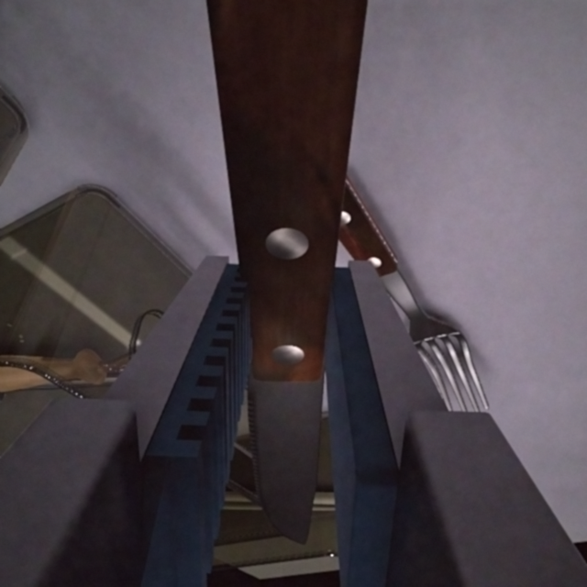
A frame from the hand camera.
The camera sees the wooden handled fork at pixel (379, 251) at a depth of 20 centimetres.
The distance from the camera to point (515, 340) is 26 centimetres.
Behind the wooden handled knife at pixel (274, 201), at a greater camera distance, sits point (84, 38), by 9 centimetres.
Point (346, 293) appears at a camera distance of 7 centimetres.
